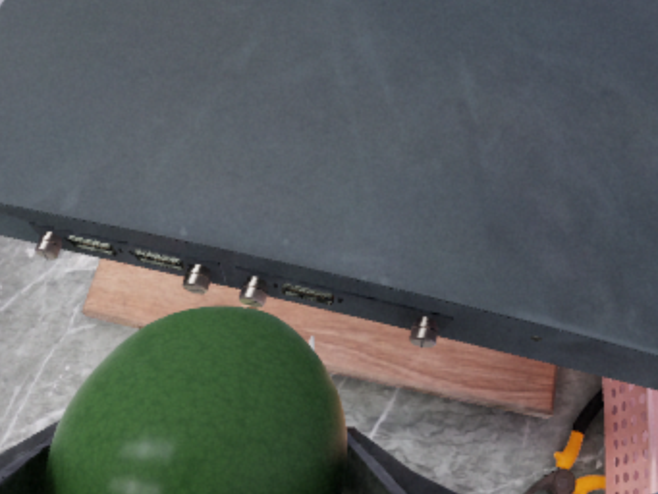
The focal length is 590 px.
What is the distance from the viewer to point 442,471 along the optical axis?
18.65 inches

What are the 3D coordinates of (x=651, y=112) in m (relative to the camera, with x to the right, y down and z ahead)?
(0.155, -0.067, 0.252)

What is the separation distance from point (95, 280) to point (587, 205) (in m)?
0.442

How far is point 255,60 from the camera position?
0.246 metres

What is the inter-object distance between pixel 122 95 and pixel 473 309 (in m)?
0.167

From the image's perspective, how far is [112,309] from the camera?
0.511 m

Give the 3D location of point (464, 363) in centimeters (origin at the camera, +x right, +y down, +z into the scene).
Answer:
(11.9, 9.9, 50.0)

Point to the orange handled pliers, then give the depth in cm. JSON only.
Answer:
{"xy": [556, 485], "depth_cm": 45.9}

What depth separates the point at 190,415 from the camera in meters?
0.099

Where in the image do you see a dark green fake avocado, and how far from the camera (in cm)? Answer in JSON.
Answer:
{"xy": [234, 400], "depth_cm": 10.4}

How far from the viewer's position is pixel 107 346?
51.1cm

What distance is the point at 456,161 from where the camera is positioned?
0.231 m

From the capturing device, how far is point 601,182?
9.15 inches

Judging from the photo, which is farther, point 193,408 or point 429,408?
point 429,408

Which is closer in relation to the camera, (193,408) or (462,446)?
(193,408)

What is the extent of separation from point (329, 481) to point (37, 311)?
501 millimetres

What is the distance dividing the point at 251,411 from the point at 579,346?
0.158m

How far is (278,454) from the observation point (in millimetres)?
102

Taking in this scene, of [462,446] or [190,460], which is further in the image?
[462,446]
